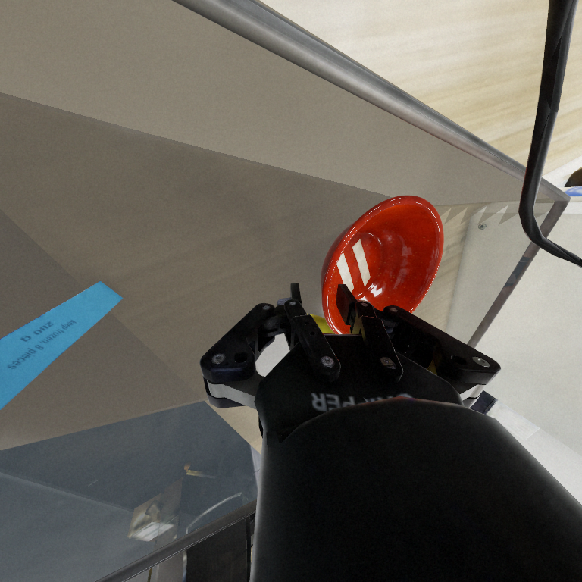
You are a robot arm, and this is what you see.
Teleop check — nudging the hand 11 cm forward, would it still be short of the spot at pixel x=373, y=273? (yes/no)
No
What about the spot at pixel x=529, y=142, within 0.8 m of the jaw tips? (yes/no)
Yes
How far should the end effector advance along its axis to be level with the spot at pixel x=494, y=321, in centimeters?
Moving straight along its axis, the tool tip reaches the level of the spot at pixel x=494, y=321 after 10.2 cm.
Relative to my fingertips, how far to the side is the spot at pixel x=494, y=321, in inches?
The horizontal offset in the image from the tool tip to the spot at pixel x=494, y=321 is 13.7 in right.
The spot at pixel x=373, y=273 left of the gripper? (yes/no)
No
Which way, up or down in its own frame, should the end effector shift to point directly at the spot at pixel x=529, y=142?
To aim directly at the spot at pixel x=529, y=142, the end effector must shift, in its own frame, up.
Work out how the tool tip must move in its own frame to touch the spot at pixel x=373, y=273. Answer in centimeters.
The hand-frame displacement from the fingertips to the spot at pixel x=373, y=273 is 9.3 cm right, 1.1 cm down and 7.7 cm forward.
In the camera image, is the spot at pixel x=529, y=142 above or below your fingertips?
In the camera image, the spot at pixel x=529, y=142 is above the fingertips.
